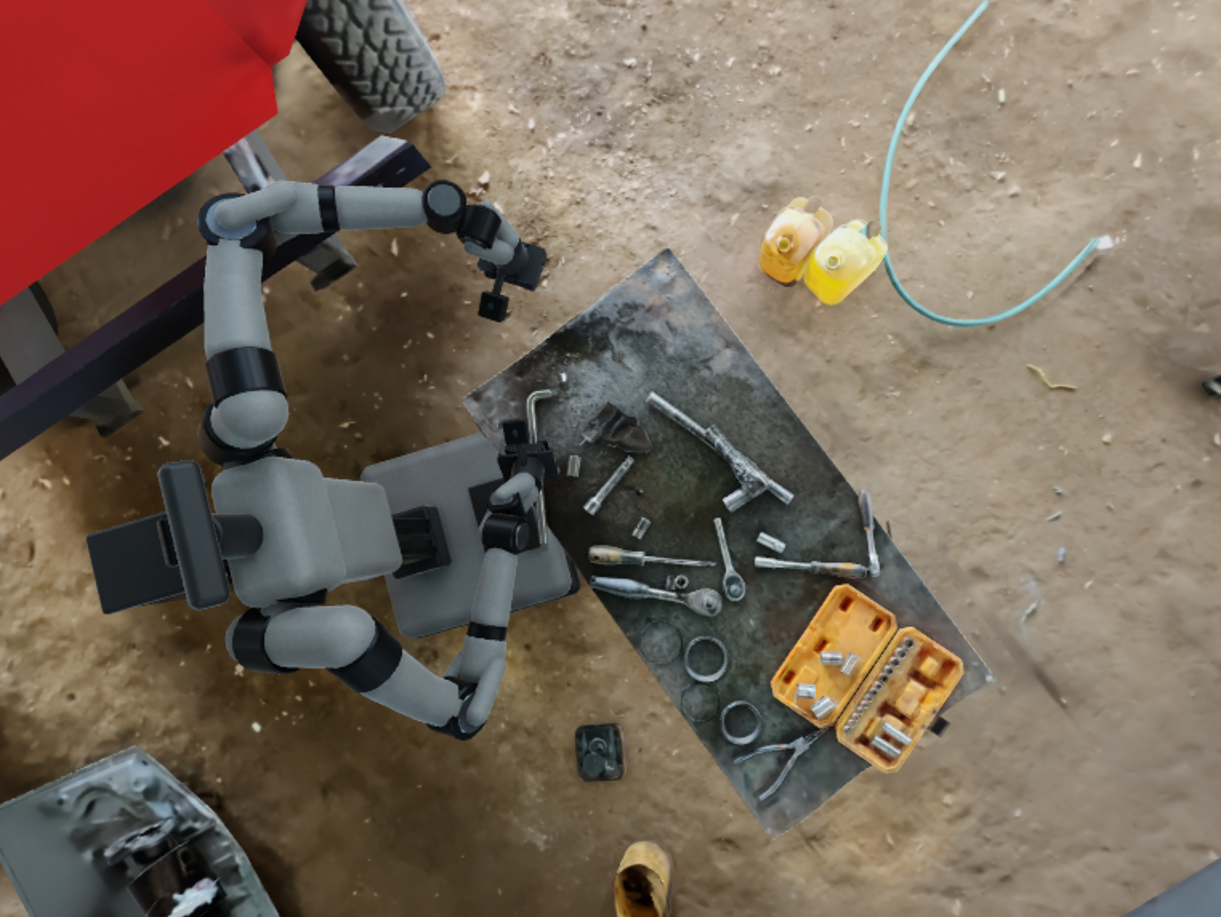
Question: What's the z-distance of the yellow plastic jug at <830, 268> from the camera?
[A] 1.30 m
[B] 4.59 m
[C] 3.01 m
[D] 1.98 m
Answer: [D]

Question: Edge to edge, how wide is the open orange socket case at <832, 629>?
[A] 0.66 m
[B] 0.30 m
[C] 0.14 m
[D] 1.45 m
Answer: [B]

